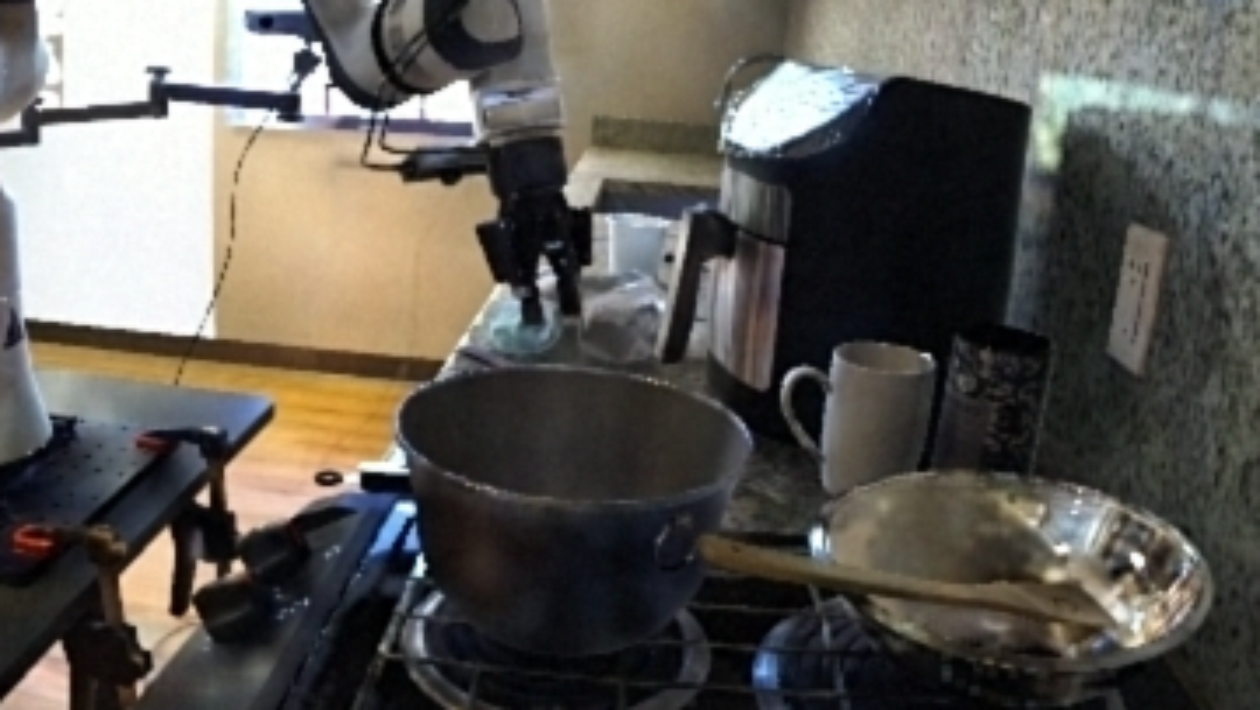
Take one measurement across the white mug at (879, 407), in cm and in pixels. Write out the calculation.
Real size ~ 12.3 cm
Edges: (794, 433), (933, 391)
Size in pixels = sqrt((933 - 794)**2 + (433 - 391)**2) = 145 px
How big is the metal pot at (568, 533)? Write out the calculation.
Real size ~ 15.9 cm
Edges: (416, 510), (723, 510)
Size in pixels = 723 - 416 = 307 px
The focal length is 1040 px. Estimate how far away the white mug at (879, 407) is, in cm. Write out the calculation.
Depth = focal length * real size / size in pixels = 1040 * 12.3 / 145 = 88.2 cm
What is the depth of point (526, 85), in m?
0.932
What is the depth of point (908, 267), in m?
0.883
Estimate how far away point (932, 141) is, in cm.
86.0
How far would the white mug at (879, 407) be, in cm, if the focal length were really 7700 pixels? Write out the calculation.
Depth = focal length * real size / size in pixels = 7700 * 12.3 / 145 = 653.2 cm
